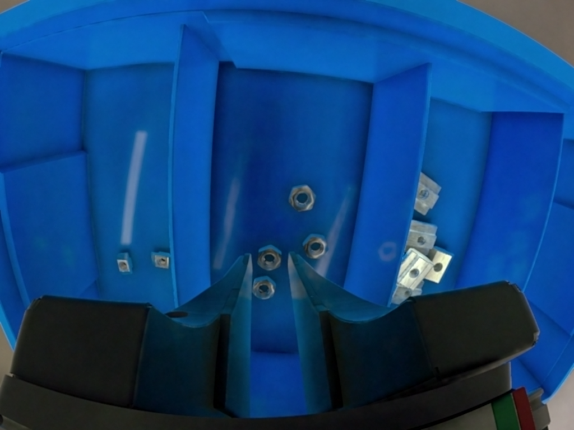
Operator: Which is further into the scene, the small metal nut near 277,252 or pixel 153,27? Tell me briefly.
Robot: The small metal nut near 277,252, I'd say.
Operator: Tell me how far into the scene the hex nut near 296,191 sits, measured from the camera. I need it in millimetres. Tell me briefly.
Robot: Around 144 mm.
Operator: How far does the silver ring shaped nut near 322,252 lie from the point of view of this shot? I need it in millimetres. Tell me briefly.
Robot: It's about 155 mm away.
